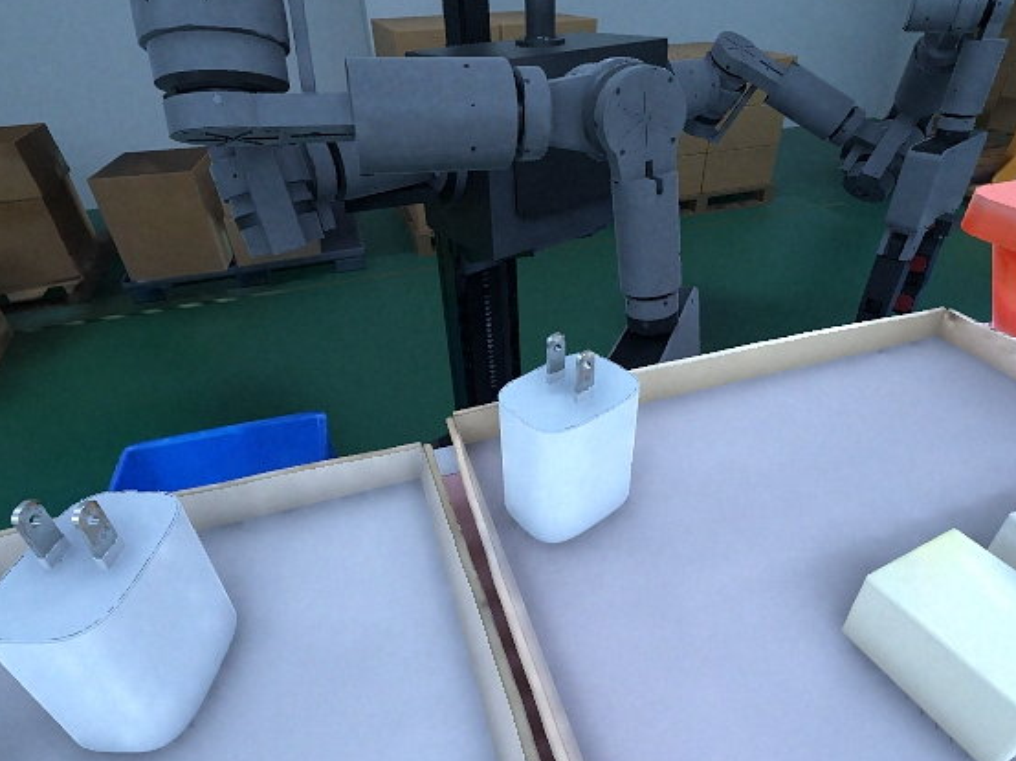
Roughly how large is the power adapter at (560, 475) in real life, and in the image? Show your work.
Physical span ≈ 6.0 cm
Edges: (554, 542), (573, 354)
Apparent span = √((573 − 554)² + (542 − 354)²) = 189 px
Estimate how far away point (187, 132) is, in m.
0.360
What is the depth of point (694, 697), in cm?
14.9
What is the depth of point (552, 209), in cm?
83.4
